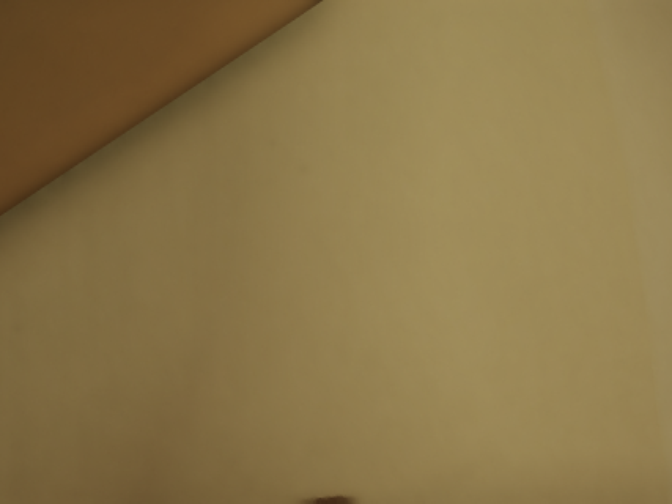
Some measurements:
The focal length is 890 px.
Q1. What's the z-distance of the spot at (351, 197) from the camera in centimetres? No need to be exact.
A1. 11 cm

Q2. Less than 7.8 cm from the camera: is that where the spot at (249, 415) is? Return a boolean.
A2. false

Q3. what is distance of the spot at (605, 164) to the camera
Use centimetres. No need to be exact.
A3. 11 cm

